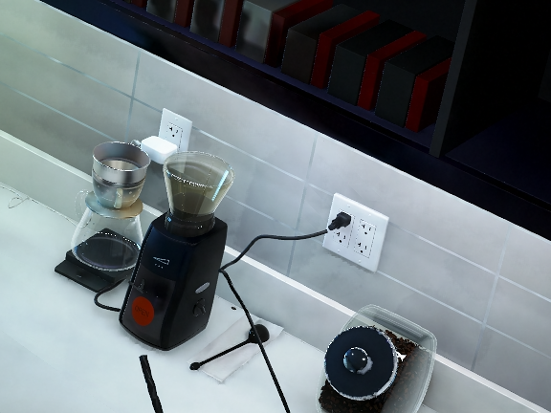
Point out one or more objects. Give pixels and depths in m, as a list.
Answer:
- white napkin [230, 359]: 3.676 m
- transparent hopper [202, 172]: 3.534 m
- jar lid [370, 351]: 3.452 m
- coffee dripper [121, 184]: 3.731 m
- black coffee grinder [168, 278]: 3.597 m
- glass carafe [107, 240]: 3.782 m

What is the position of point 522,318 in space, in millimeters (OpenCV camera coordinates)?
(428, 194, 3494)

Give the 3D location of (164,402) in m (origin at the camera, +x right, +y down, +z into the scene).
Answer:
(-0.195, 0.342, 3.530)

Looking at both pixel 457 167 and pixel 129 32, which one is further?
pixel 129 32

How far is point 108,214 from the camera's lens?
12.352ft

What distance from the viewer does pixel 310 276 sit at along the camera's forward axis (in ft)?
12.242

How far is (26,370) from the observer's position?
3.541 m

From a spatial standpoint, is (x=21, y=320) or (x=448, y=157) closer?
(x=448, y=157)

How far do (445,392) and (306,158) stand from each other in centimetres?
48.9

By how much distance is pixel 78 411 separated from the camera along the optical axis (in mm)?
3463

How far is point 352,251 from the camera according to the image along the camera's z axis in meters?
3.646

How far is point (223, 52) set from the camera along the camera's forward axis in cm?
326.3

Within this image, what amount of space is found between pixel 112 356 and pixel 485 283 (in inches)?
26.81

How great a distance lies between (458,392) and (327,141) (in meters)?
0.505

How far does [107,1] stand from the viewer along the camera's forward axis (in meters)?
3.347

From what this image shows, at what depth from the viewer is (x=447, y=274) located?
3.554 meters

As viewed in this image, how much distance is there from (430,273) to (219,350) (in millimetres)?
423

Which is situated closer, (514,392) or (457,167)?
(457,167)
